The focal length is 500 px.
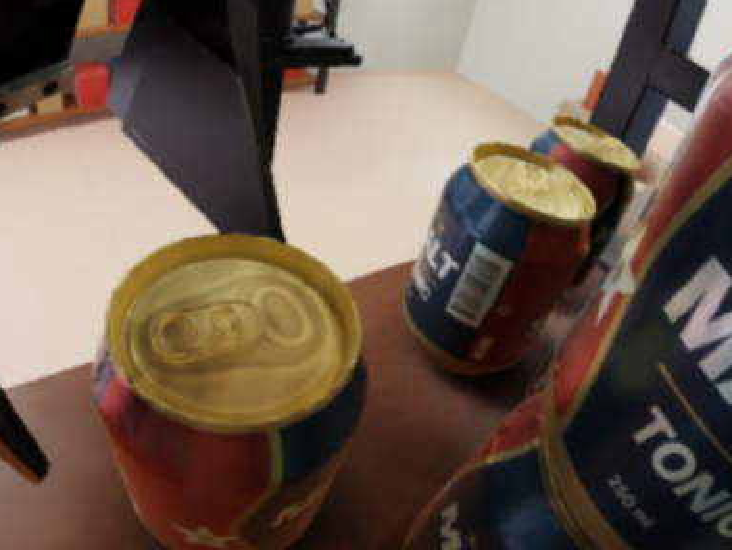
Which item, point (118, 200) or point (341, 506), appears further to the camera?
point (118, 200)

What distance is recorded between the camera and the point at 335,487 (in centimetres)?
17.0

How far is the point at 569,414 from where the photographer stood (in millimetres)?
78

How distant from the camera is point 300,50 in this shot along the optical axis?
46.0cm

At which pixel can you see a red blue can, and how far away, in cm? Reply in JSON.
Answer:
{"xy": [218, 443], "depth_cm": 8.4}

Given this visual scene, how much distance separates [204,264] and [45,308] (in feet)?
5.194

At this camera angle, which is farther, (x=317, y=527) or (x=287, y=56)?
(x=287, y=56)

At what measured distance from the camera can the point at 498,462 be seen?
0.103 meters

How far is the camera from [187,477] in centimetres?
8.5

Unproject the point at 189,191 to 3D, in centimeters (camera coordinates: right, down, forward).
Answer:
(-5.5, -2.6, 14.7)

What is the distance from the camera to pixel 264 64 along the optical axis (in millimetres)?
440

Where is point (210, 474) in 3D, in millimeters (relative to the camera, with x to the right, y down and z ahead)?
(-28, 38, 85)

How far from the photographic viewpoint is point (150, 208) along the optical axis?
1.842 meters

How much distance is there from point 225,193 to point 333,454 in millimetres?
82

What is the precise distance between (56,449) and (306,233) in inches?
71.15

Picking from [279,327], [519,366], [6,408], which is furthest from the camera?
[519,366]

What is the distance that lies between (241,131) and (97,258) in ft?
5.601

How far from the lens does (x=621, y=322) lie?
7.0 centimetres
